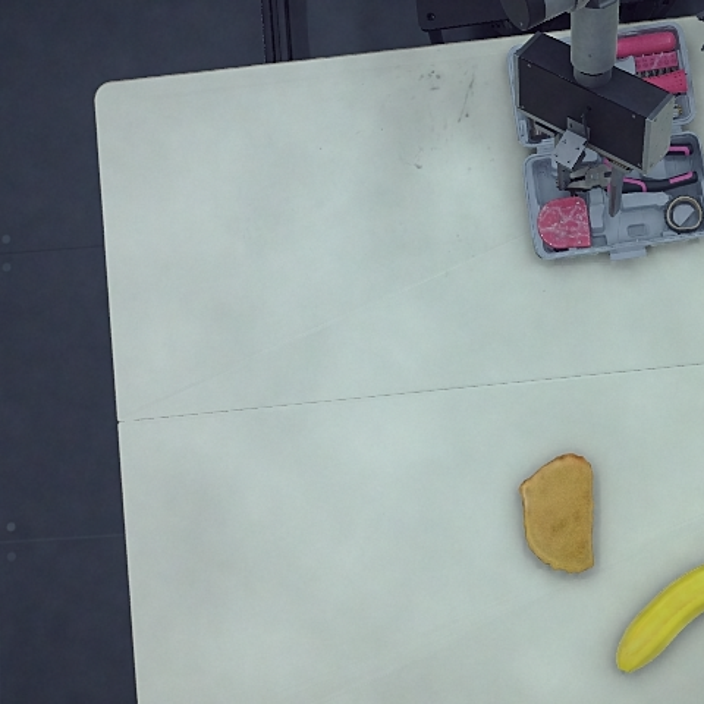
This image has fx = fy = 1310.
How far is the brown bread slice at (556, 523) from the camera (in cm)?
140.4
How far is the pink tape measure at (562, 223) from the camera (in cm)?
148.6
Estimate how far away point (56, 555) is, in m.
2.20
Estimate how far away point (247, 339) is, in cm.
148.1
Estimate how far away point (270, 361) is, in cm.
147.6
